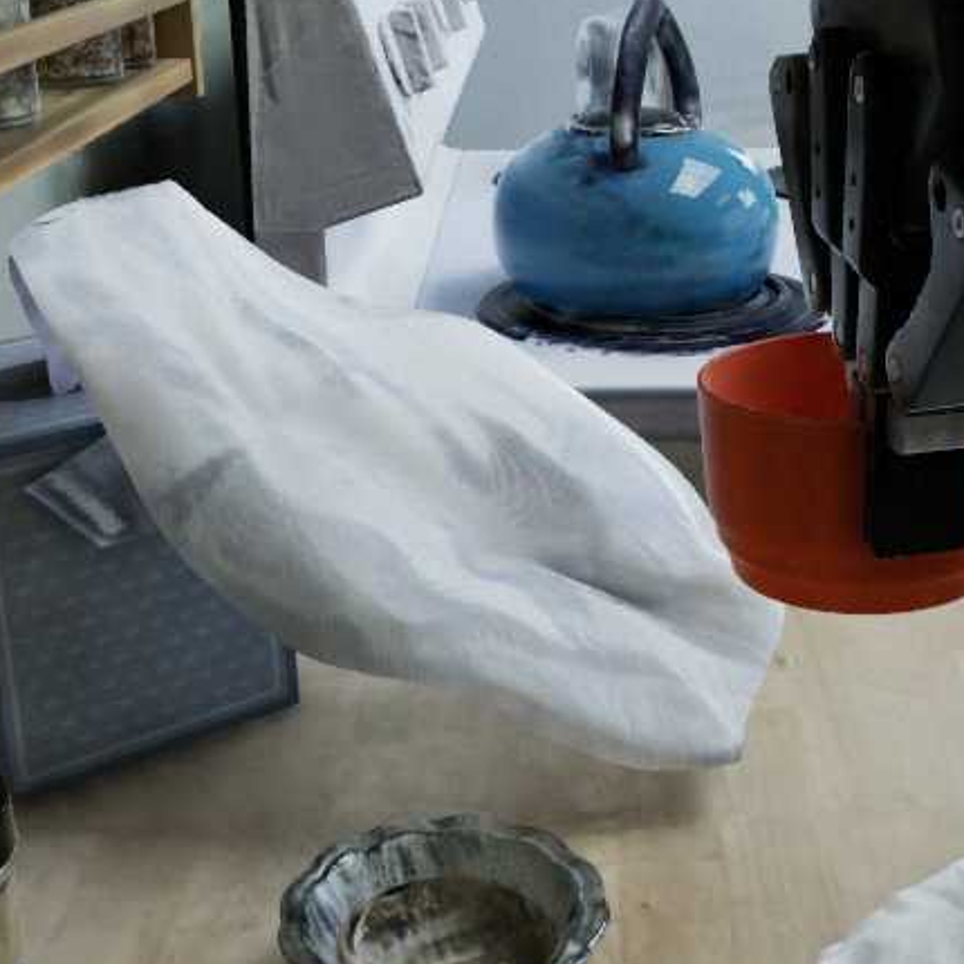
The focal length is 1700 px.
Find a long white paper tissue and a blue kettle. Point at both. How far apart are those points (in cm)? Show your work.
Long white paper tissue: pixel (404, 456), depth ≈ 57.4 cm
Blue kettle: pixel (649, 191), depth ≈ 105.0 cm
Offset across the image ≈ 17.4 cm
Depth offset = 105.0 − 57.4 = 47.6 cm
Straight-line distance = √(offset across the image² + depth offset²) = √(17.4² + 47.6²) = 50.7 cm
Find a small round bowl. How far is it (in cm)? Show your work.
Pixel: (501, 935)
Edges: (280, 920), (609, 920)
Apparent size = 609 − 280 = 329 px
Real size ≈ 8.9 cm
Distance from the camera = focal length × real size / apparent size = 1700 × 8.9 / 329 = 46.0 cm
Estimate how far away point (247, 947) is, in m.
0.495
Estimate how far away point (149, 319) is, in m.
0.537
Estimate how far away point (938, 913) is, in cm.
48.1
